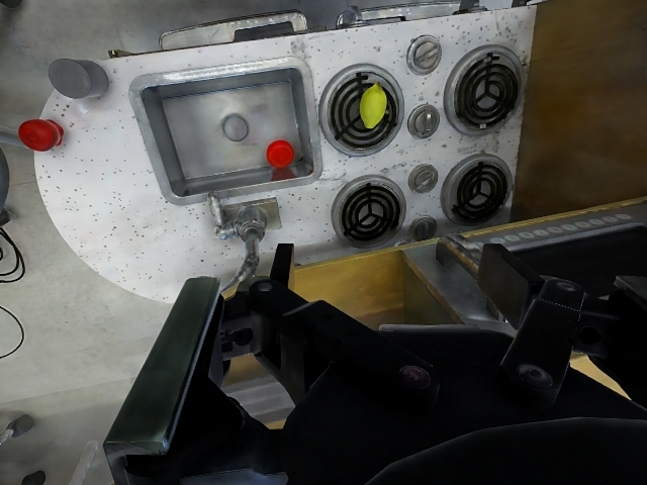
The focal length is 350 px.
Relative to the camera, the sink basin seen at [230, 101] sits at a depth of 56 cm.
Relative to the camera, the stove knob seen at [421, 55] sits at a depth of 51 cm.
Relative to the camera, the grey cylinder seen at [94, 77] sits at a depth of 42 cm.
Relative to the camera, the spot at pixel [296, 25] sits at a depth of 59 cm.
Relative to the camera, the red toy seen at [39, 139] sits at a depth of 44 cm.
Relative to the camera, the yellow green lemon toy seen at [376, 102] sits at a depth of 49 cm.
